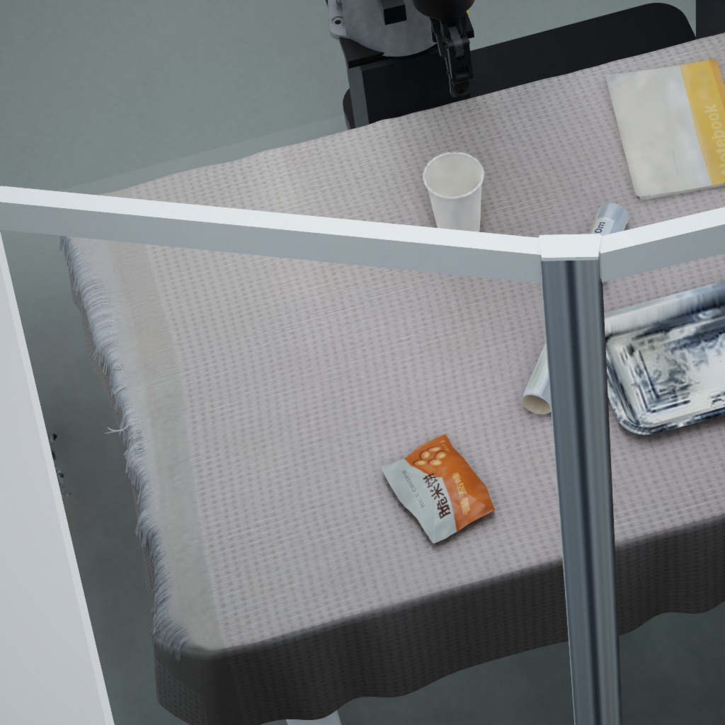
How far is it from the spot at pixel 686,178 over to the spot at pixel 462,515, in feet? Round it.
Answer:
They're about 2 feet apart.
I want to know how far the white cup @ 465,176 is from the camera. Use feet. Round it.
Answer:
Close to 11 feet.
The spot at pixel 716,340 is less than 20 feet from camera, true?
Answer:
yes
What's the z-distance of the spot at pixel 462,515 from the camera, in feet? Round it.
Answer:
11 feet.
Tell me the distance between the spot at pixel 680,182 and the white cup @ 465,176. Use feet. Round it.
Answer:
Approximately 1 foot.
Estimate the distance from the camera to the spot at pixel 609,383. Use feet. Round it.
Answer:
11 feet, roughly.
